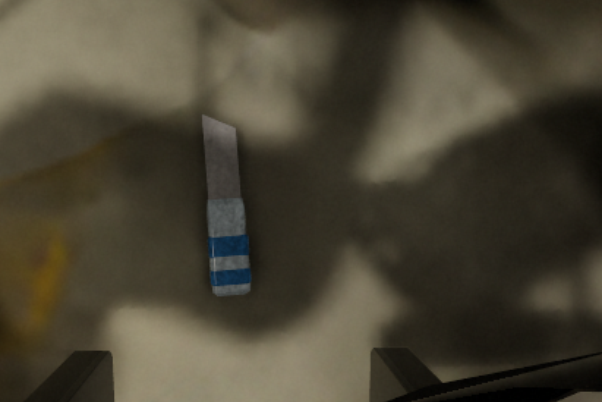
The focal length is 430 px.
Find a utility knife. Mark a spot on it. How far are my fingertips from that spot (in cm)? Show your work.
Where the fingertips would meet: at (241, 398), depth ~ 8.5 cm
Utility knife: at (223, 207), depth ~ 23.5 cm
Forward = object depth - fingertip depth = 23.5 - 8.5 = 15.0 cm
Right of the fingertips ~ -0.9 cm
Down from the fingertips ~ -4.3 cm
Distance = sqrt(forward**2 + right**2 + down**2) = sqrt(15.0**2 + (-0.9)**2 + (-4.3)**2) = 15.6 cm
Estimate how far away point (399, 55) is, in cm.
24.3
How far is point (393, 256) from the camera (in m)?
0.246
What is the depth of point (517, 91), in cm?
24.6
